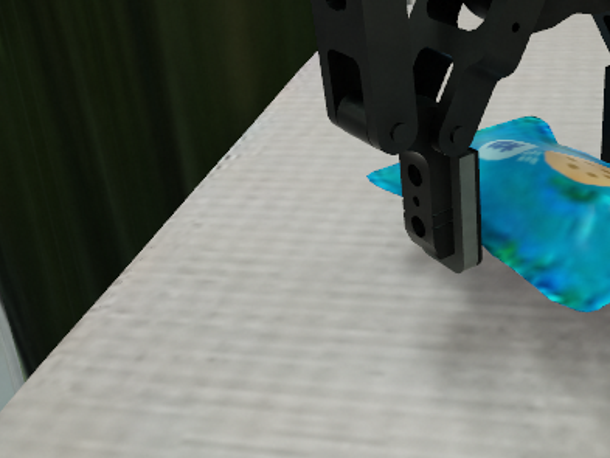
Input: How distant is the blue wrapped snack packet at (573, 213) from point (519, 121)?
(a) 17.8 cm
(b) 1.9 cm
(c) 4.0 cm
(d) 8.4 cm
Output: d
Input: Please verify whether the lens is less than 40 cm from point (548, 137).
(a) No
(b) Yes
Output: b
Input: How far does the camera sit from the blue wrapped snack packet at (573, 213)?
(a) 11.3 cm
(b) 23.6 cm
(c) 34.0 cm
(d) 16.3 cm
Output: b
Input: Can you estimate how far point (466, 92) is from point (505, 213)?
(a) 6.8 cm
(b) 3.4 cm
(c) 4.8 cm
(d) 2.4 cm
Output: c
Input: What depth would a depth sensor at the camera report for point (505, 213)?
(a) 25.1 cm
(b) 81.1 cm
(c) 37.1 cm
(d) 54.9 cm
Output: a
Input: Distance from camera: which is greater, point (544, 143) or point (519, 201)?
(a) point (519, 201)
(b) point (544, 143)
Output: b
